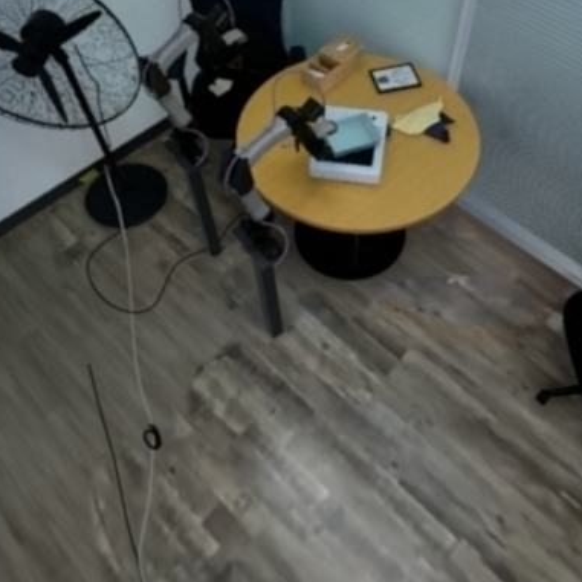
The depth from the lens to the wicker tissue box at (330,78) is 2.44 metres.
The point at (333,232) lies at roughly 2.98 metres from the camera.
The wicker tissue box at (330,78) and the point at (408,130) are 0.43 metres apart.
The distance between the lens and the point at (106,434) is 2.58 metres.
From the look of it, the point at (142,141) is 3.33 metres from the camera.
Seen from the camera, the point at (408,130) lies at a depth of 2.32 metres.
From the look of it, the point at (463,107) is 2.39 metres from the camera.
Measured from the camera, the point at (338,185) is 2.21 metres away.
